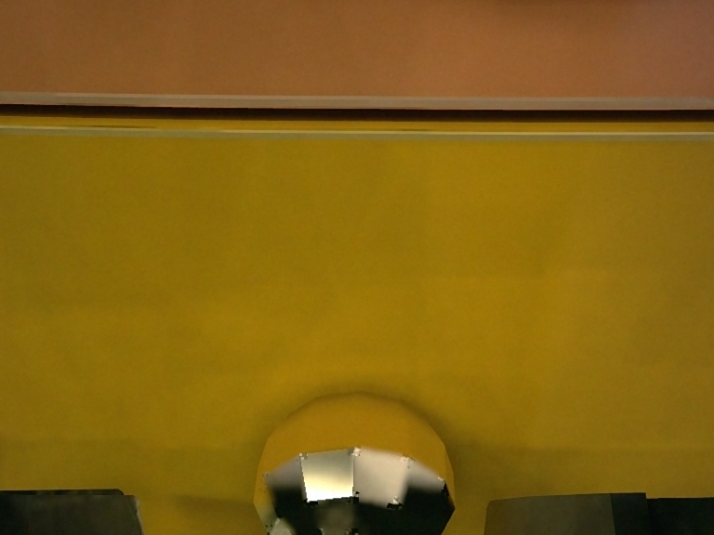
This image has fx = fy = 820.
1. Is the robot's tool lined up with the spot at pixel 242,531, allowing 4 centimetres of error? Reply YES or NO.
YES
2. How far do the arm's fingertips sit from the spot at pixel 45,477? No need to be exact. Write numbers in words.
four centimetres
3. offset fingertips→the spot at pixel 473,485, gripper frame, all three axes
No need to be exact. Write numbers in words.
right by two centimetres, down by one centimetre and forward by one centimetre
